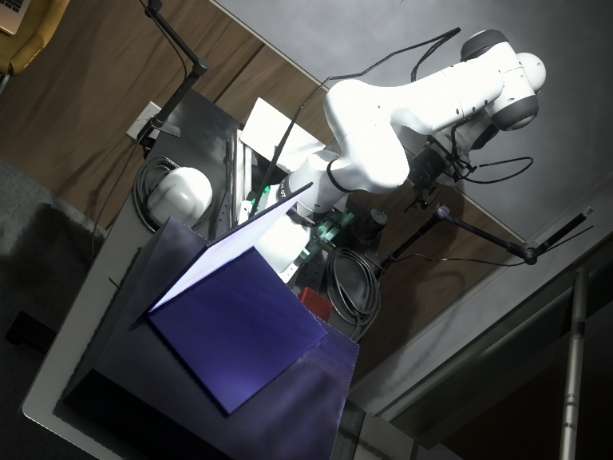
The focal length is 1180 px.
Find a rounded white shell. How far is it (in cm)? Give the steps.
Position in the image: (190, 200)
Opposite edges: (159, 182), (201, 215)
Apparent size = sqrt((201 - 159)**2 + (215 - 182)**2) = 53 px
True size ~ 10.8 cm
Distance = focal length * true size / apparent size = 1180 * 10.8 / 53 = 240.5 cm
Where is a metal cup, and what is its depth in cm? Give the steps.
Position in the image: (372, 217)
Opposite edges: (355, 238), (383, 211)
Apparent size = sqrt((383 - 355)**2 + (238 - 211)**2) = 39 px
True size ~ 9.4 cm
Distance = focal length * true size / apparent size = 1180 * 9.4 / 39 = 284.4 cm
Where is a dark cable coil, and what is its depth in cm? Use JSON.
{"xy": [139, 200], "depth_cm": 246.9}
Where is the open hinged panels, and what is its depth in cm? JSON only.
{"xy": [252, 319], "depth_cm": 226.6}
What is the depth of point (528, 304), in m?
3.470
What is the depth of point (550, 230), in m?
3.264
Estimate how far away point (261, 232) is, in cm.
230.9
